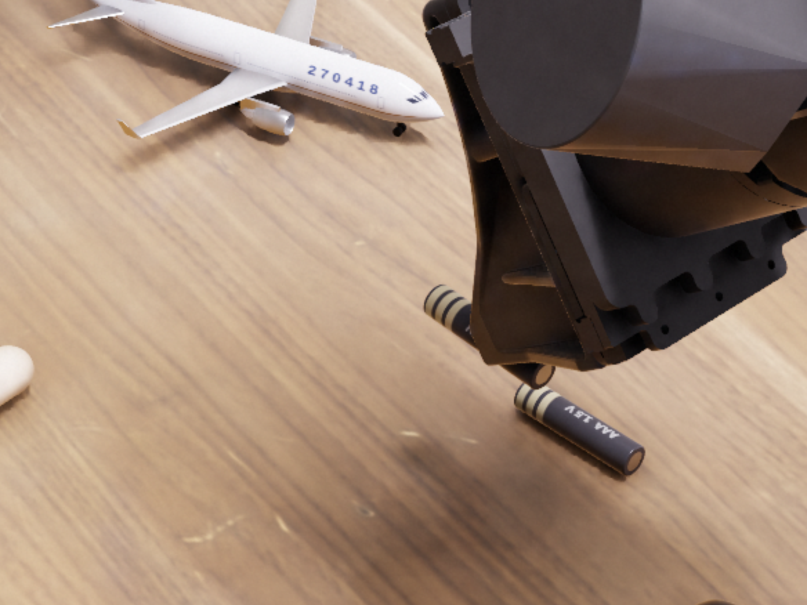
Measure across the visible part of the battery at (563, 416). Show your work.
True size ≈ 4.5 cm
Edge pixels: (518, 388), (641, 465)
Size in pixels = √((641 − 518)² + (465 − 388)²) = 145 px
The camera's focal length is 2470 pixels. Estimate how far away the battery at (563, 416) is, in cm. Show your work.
Depth = focal length × true size / size in pixels = 2470 × 4.5 / 145 = 76.7 cm
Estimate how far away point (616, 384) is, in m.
0.758
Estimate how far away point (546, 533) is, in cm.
70.8
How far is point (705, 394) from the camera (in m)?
0.754
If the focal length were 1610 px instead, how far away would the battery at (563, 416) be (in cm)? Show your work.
Depth = focal length × true size / size in pixels = 1610 × 4.5 / 145 = 50.0 cm
